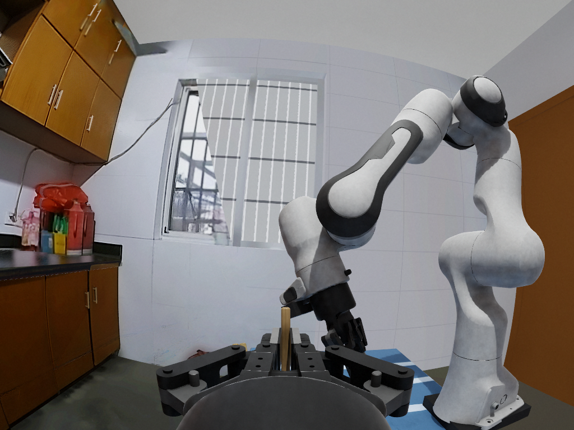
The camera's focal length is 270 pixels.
| the blue carton at pixel (42, 244) camera range | 125.5 cm. |
| greater camera distance (the spot at pixel (250, 362), the spot at pixel (522, 277)) | The spot at pixel (522, 277). |
| front-most of the spot at pixel (261, 356), the spot at pixel (292, 361) | The spot at pixel (261, 356). |
